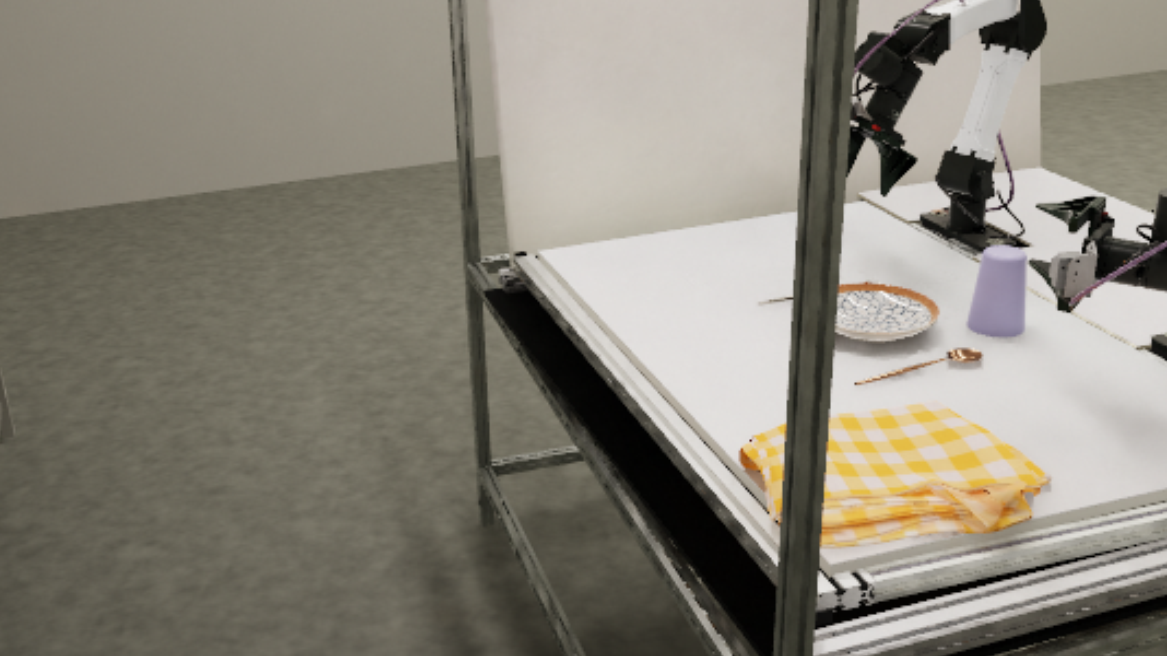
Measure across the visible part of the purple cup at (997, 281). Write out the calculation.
Actual size ≈ 14.0 cm
Endpoints: (994, 336), (1000, 245)
Apparent size = √((1000 − 994)² + (336 − 245)²) = 91 px
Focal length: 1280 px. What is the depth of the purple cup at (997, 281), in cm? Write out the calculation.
Distance = focal length × actual size ÷ apparent size = 1280 × 14.0 ÷ 91 = 196.9 cm
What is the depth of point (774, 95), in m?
2.518
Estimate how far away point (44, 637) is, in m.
2.648
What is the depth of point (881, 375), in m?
1.848
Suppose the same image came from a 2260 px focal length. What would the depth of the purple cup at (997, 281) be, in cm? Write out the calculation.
Distance = focal length × actual size ÷ apparent size = 2260 × 14.0 ÷ 91 = 347.7 cm
